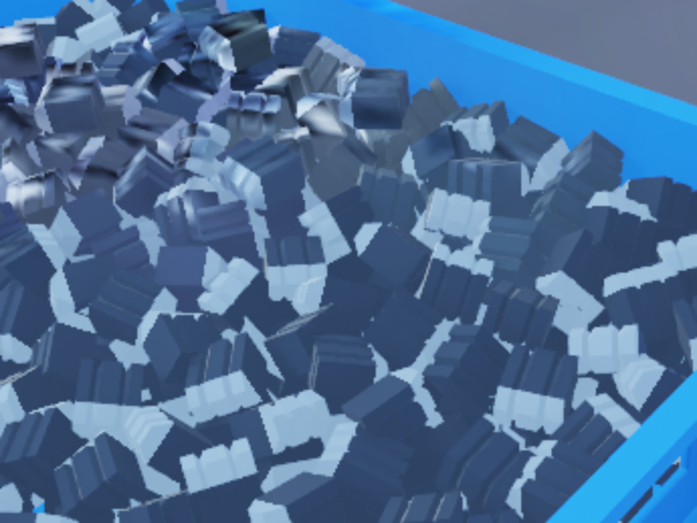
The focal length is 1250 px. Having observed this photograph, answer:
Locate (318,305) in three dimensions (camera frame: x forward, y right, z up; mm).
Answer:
(380, -9, -14)

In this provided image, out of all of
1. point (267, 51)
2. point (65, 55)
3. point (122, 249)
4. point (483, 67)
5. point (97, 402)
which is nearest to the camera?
point (97, 402)

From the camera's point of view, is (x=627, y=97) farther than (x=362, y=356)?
Yes

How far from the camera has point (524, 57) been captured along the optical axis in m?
0.44

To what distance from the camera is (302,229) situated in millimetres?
431

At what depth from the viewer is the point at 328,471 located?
1.076ft

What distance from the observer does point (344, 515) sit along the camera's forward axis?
0.33 m

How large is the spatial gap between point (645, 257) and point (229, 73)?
0.19 m

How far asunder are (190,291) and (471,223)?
0.09 metres

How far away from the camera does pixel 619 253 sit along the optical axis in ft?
1.29

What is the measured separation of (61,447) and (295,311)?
0.292 ft

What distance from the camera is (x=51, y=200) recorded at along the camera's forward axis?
0.44 m

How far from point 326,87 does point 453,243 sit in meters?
0.10

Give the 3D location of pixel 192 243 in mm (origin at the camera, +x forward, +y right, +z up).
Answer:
(431, -54, 6)

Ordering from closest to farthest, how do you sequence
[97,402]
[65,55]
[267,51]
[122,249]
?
[97,402], [122,249], [267,51], [65,55]

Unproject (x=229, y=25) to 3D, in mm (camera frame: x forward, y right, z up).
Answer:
(496, -47, 94)

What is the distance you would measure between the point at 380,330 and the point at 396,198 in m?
0.07

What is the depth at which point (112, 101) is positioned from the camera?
0.49m

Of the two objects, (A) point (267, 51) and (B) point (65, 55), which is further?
(B) point (65, 55)

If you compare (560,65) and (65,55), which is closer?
(560,65)

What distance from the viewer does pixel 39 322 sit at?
1.311 ft

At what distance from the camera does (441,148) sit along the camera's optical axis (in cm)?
43.6

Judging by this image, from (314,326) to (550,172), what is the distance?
111mm
